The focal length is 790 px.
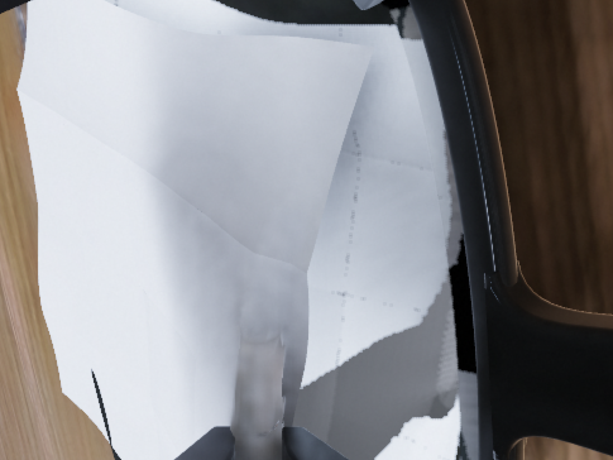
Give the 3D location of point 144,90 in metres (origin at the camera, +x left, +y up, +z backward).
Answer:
(0.037, 0.032, -0.179)

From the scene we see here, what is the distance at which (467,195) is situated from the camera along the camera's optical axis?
14.4cm

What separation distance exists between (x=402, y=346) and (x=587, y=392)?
0.040 meters

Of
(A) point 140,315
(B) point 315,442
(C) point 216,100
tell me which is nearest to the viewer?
(B) point 315,442

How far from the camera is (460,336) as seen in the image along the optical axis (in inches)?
6.09

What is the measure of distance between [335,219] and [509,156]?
60mm

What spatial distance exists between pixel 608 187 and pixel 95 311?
0.146 m

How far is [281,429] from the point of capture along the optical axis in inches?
5.57

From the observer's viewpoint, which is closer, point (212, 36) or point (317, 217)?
point (317, 217)

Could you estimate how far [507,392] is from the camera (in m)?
0.147

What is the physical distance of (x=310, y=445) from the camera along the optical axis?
0.432ft

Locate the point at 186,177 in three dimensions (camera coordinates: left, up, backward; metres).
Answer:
(0.025, 0.011, -0.162)

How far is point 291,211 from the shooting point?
0.452 ft

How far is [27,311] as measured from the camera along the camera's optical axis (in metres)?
0.420

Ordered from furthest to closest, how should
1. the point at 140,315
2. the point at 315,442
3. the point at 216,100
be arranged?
the point at 140,315 → the point at 216,100 → the point at 315,442

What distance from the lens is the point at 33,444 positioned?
1.506 feet

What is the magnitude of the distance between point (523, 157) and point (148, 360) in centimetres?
11.1

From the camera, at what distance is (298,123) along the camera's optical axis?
142 mm

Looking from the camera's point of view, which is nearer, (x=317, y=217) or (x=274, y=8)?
(x=317, y=217)

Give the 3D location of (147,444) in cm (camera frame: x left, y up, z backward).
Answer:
(4.8, -6.4, -23.3)

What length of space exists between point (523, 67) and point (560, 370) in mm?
88
